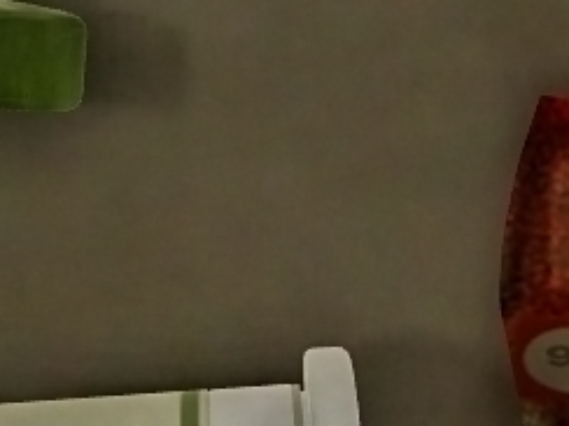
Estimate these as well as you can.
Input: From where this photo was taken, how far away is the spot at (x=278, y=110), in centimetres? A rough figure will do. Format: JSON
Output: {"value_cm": 20}
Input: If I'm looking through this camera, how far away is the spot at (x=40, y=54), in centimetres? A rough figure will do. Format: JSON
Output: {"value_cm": 18}
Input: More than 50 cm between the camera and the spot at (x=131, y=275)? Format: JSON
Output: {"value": false}
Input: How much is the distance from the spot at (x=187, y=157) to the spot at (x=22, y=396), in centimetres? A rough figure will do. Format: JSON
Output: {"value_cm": 3}
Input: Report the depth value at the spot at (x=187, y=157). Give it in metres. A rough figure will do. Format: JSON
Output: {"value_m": 0.20}
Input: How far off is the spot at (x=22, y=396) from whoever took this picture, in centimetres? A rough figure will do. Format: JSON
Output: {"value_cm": 21}
